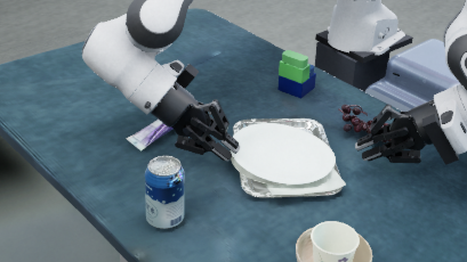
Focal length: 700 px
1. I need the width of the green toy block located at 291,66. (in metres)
About 0.07 metres across.
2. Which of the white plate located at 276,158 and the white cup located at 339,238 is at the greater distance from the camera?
The more distant is the white plate.
